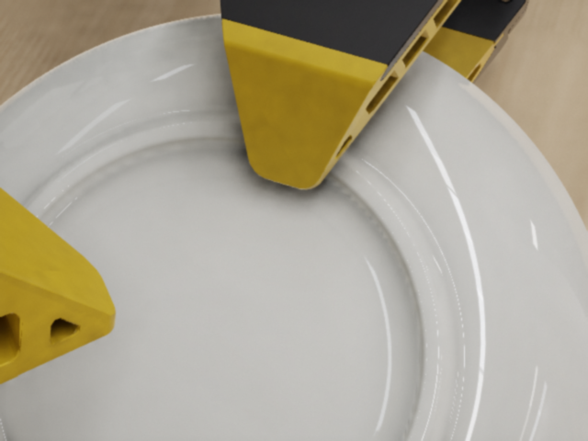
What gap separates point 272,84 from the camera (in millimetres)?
353

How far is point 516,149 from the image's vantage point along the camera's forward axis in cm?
38.8

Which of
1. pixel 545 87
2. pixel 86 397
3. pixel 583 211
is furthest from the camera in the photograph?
pixel 545 87

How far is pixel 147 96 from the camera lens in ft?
1.280

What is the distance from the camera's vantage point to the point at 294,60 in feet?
1.141

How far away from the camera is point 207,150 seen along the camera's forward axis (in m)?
0.384

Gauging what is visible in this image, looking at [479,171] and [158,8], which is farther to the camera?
[158,8]

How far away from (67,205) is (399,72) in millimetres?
83

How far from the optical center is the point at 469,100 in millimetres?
392

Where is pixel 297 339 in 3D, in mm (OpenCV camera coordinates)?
(1, 26, 372)

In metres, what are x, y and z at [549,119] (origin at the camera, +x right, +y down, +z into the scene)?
(0.079, -0.031, 0.523)

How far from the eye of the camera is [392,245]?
0.370 metres

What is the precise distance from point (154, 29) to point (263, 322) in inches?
3.17

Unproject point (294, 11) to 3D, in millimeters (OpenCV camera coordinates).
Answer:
(0, -43, 348)

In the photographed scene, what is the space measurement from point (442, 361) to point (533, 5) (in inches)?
8.88

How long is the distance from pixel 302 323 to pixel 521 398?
0.165 ft

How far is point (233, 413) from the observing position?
37.1cm

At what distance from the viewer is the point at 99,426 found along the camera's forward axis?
0.375 m

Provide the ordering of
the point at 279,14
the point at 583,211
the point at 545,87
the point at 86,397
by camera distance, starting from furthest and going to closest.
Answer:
the point at 545,87
the point at 583,211
the point at 86,397
the point at 279,14

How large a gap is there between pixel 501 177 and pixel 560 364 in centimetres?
4.4

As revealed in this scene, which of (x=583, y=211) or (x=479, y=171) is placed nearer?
(x=479, y=171)

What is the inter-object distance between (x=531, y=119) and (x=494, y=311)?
168 mm
